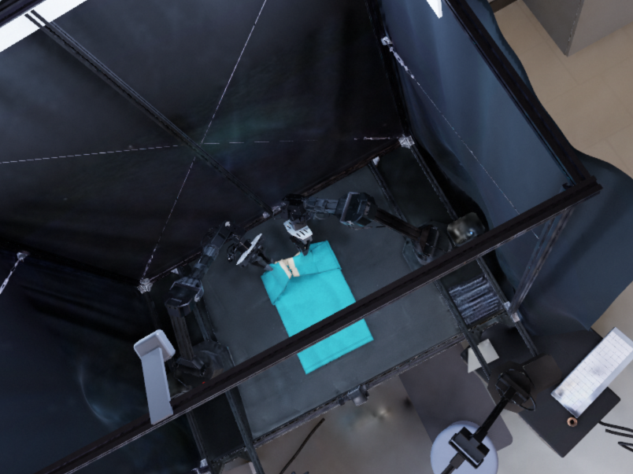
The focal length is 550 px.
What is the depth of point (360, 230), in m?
2.066
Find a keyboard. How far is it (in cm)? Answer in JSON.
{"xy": [574, 395], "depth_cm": 197.7}
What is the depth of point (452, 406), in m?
2.551
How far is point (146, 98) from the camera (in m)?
1.315
